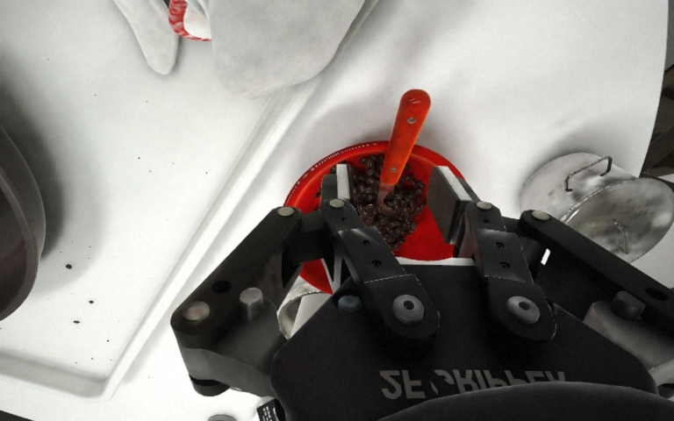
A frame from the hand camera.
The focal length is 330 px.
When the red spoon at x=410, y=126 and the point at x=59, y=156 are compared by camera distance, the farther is the point at x=59, y=156.
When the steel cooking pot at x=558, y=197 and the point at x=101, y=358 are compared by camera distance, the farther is the point at x=101, y=358.
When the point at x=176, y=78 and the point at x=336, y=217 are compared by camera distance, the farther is the point at x=176, y=78.
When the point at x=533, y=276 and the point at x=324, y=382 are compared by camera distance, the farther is the point at x=533, y=276.
